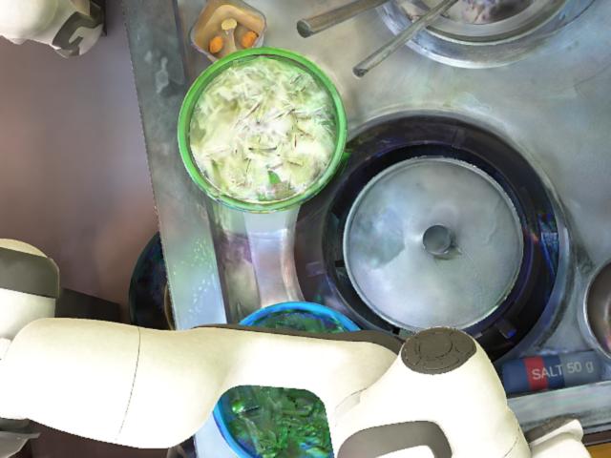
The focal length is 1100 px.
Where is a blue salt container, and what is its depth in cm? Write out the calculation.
Location: (521, 371)
Edges: (503, 377), (599, 366)
Span in pixels = sqrt((599 - 503)^2 + (377 - 366)^2) = 97 px
Real span ≈ 13.9 cm
Depth = focal length * real span / span in pixels = 1100 * 13.9 / 97 = 157.6 cm
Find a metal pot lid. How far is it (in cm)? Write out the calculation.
Location: (410, 233)
Edges: (342, 249), (523, 237)
Span in pixels = sqrt((523 - 342)^2 + (249 - 237)^2) = 181 px
Real span ≈ 25.0 cm
Depth = focal length * real span / span in pixels = 1100 * 25.0 / 181 = 151.9 cm
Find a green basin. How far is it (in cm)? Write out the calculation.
Location: (205, 184)
Edges: (177, 130), (347, 130)
Span in pixels = 347 - 177 = 170 px
Real span ≈ 24.0 cm
Depth = focal length * real span / span in pixels = 1100 * 24.0 / 170 = 155.3 cm
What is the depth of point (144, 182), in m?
2.403
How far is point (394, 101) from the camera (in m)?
1.666
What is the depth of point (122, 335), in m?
1.002
